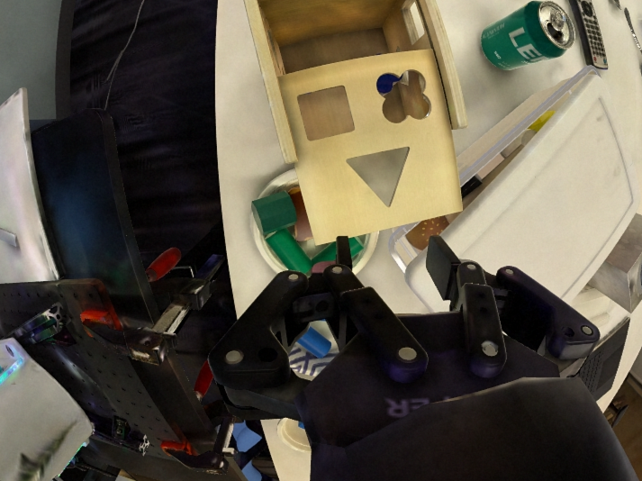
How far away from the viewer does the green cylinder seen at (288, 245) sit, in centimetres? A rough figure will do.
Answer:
34cm
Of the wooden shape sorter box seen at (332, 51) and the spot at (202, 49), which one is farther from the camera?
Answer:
the spot at (202, 49)
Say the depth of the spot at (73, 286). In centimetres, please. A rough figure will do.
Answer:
21cm
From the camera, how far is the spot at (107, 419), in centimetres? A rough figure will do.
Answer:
29cm
